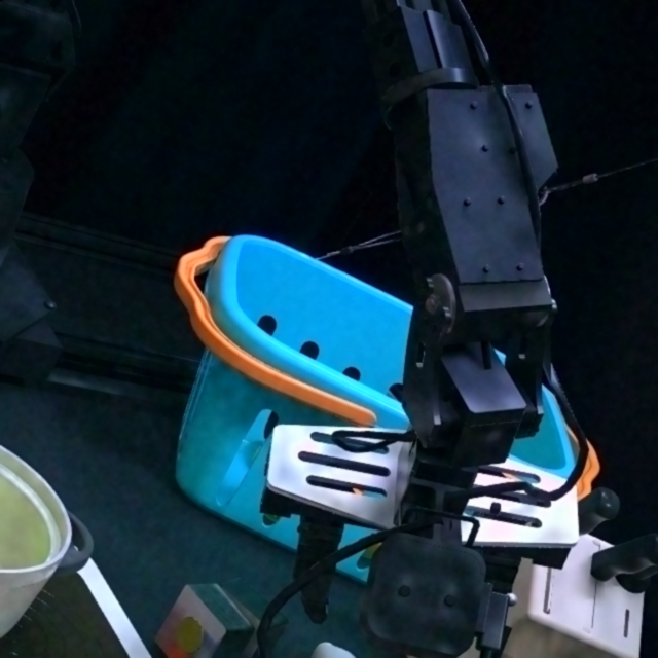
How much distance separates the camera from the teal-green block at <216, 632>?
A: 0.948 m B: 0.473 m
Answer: A
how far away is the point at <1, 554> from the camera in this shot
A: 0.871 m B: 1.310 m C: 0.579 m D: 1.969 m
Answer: A
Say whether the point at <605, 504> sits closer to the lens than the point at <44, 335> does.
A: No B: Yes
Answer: B
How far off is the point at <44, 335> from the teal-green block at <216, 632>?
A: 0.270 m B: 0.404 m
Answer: A
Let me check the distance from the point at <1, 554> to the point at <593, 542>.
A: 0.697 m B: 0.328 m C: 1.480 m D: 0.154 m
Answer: B
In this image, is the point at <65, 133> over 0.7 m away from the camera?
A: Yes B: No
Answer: A
